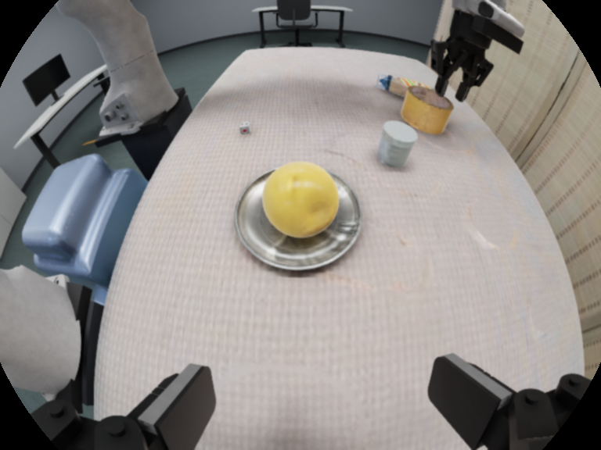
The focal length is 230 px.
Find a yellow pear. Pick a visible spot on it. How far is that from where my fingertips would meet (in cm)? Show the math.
Where the fingertips would meet: at (326, 383), depth ~ 7.2 cm
Yellow pear: at (301, 201), depth ~ 18.3 cm
Forward = object depth - fingertip depth = 18.3 - 7.2 = 11.1 cm
Right of the fingertips ~ -0.9 cm
Down from the fingertips ~ -8.0 cm
Straight-line distance = sqrt(forward**2 + right**2 + down**2) = sqrt(11.1**2 + (-0.9)**2 + (-8.0)**2) = 13.7 cm
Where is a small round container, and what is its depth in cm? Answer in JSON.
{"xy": [391, 156], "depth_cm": 27.9}
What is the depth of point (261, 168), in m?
0.295
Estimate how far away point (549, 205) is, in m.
0.309
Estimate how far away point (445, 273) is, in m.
0.213
